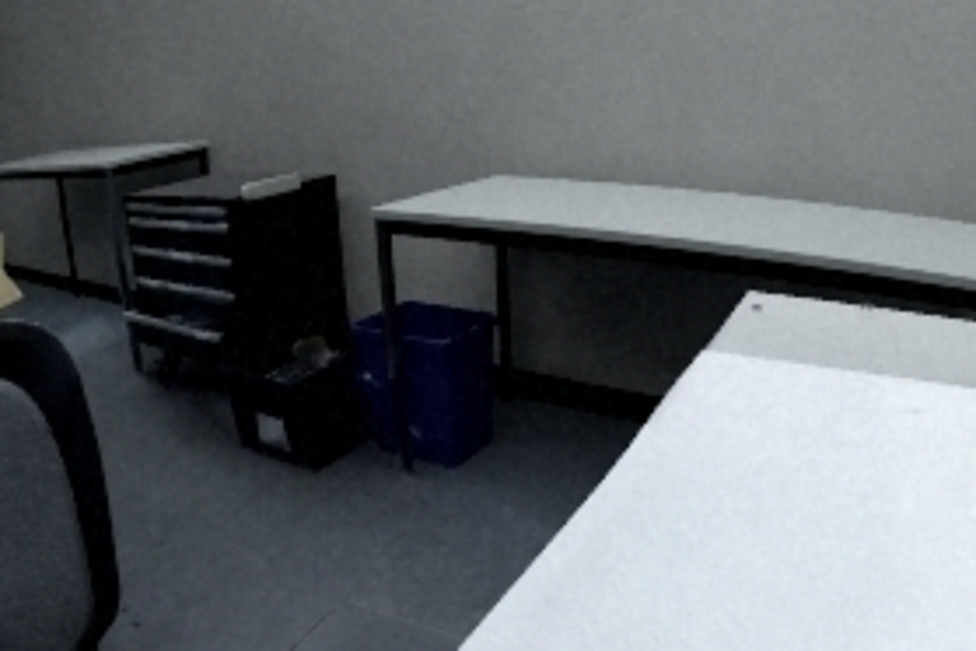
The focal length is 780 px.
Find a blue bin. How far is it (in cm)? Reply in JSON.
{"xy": [442, 365], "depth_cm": 205.2}
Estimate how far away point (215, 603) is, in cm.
156.9
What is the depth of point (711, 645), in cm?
23.5
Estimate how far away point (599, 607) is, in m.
0.254
